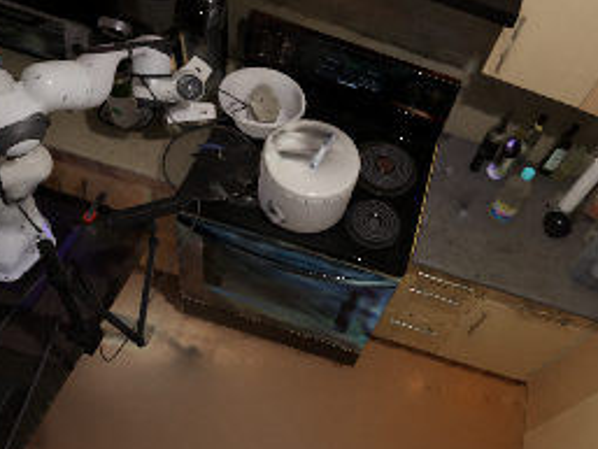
[request] Estimate depth: the point at column 94, row 131. In metres, please. No need to be exact.
[reply] 2.1
[request] Need to know if the drawer at pixel column 438, row 303 is further from the camera than the point at column 31, row 310. Yes or no?
[reply] yes
[request] Could you estimate how far the point at column 522, row 50 is from the camera, in metres? No need to be exact.
[reply] 1.5
[request] am i right that the point at column 305, row 201 is further from camera than the point at column 543, row 408
Yes or no?
[reply] no
[request] Find the distance between the point at column 305, row 201 and the drawer at pixel column 438, row 303. In metres, please. No need to be exact.
[reply] 0.8
